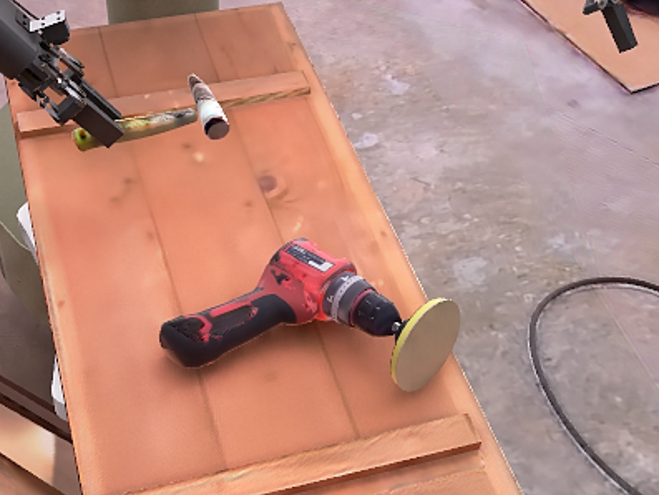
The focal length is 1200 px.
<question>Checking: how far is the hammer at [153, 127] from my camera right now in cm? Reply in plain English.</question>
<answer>I'd estimate 123.0 centimetres.</answer>
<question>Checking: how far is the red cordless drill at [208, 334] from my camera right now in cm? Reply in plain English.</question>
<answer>I'd estimate 112.8 centimetres.</answer>
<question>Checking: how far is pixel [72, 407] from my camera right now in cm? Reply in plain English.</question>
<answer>I'd estimate 111.9 centimetres.</answer>
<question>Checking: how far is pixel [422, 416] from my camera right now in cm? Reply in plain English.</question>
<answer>I'd estimate 112.6 centimetres.</answer>
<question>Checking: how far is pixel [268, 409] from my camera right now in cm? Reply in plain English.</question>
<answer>I'd estimate 112.5 centimetres.</answer>
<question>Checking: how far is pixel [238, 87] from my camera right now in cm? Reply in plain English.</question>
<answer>I'd estimate 145.7 centimetres.</answer>
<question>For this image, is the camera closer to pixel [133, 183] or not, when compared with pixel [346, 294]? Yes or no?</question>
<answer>no</answer>
